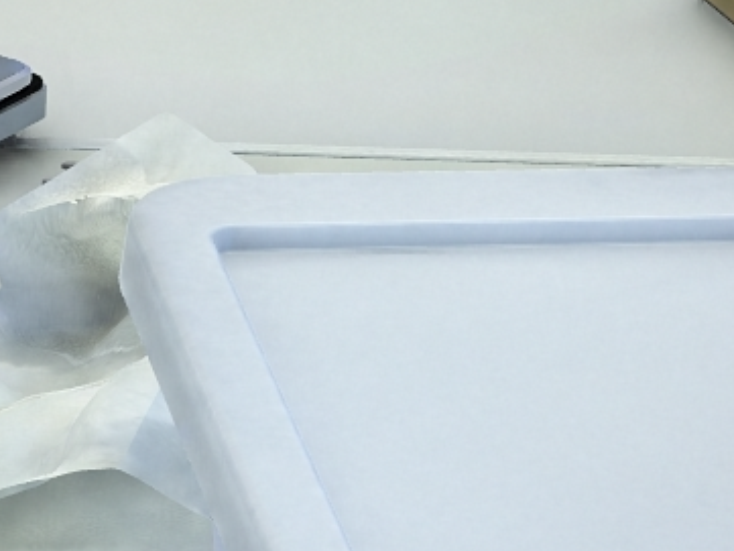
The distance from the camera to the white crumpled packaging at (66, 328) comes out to 122 centimeters.
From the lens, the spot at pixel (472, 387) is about 96 centimeters away.
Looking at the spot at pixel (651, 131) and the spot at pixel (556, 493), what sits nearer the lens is the spot at pixel (556, 493).
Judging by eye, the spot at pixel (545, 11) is 147 centimeters from the camera.
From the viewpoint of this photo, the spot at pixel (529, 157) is 137 centimeters away.
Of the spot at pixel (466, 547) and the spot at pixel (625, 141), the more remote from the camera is the spot at pixel (625, 141).
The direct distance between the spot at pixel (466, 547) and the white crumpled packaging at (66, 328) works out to 33 centimeters.
